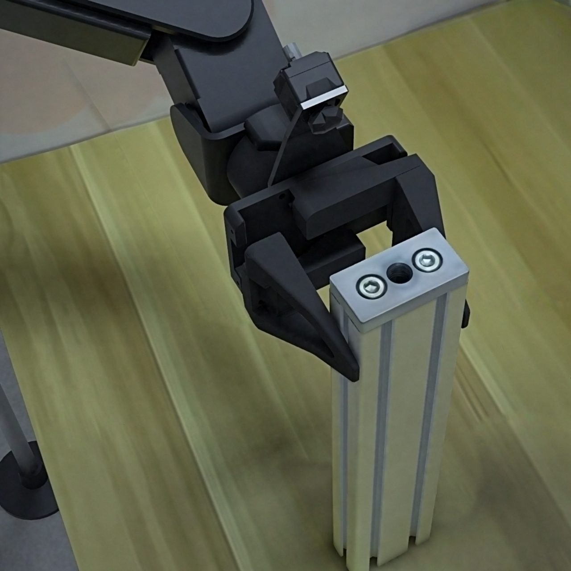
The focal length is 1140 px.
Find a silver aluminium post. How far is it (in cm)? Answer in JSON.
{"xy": [395, 320], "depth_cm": 53.5}
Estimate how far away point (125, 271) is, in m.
0.922
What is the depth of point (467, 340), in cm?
87.6
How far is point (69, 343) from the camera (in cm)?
88.5
